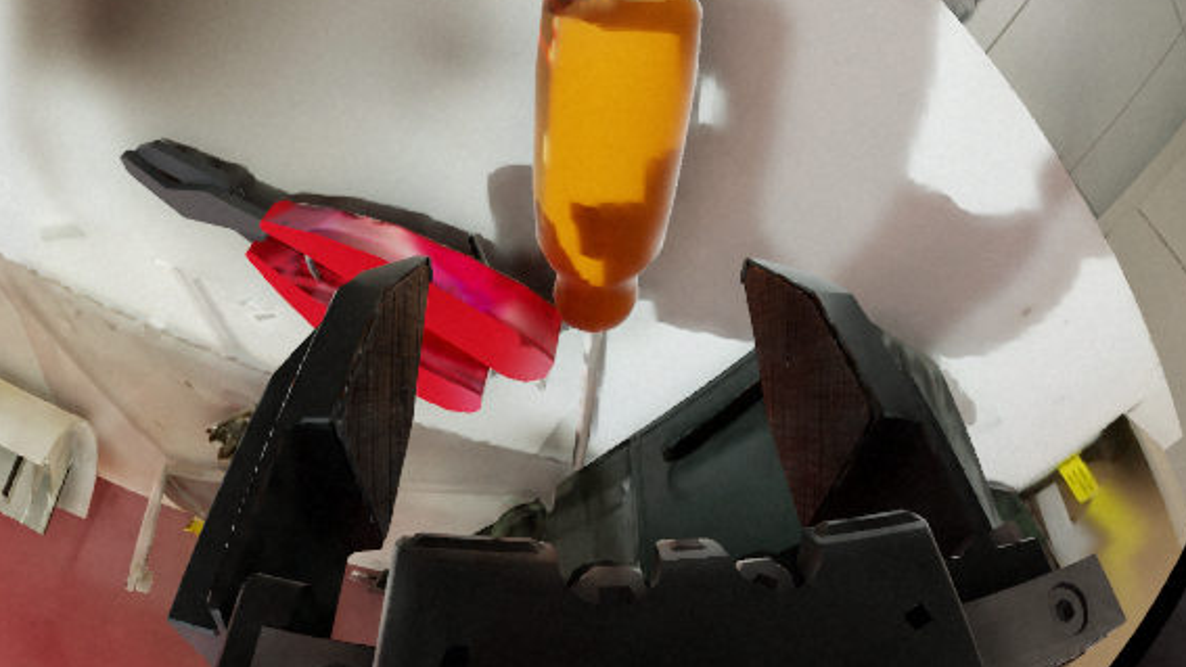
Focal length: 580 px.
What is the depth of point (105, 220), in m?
0.145
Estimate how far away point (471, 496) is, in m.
0.268
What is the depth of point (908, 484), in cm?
5.6
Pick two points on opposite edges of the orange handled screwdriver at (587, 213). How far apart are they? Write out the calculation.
Actual size: about 2.8 cm
Endpoints: (533, 207), (666, 222)
Size in the image = sqrt((666 - 533)^2 + (222 - 207)^2) = 134 px
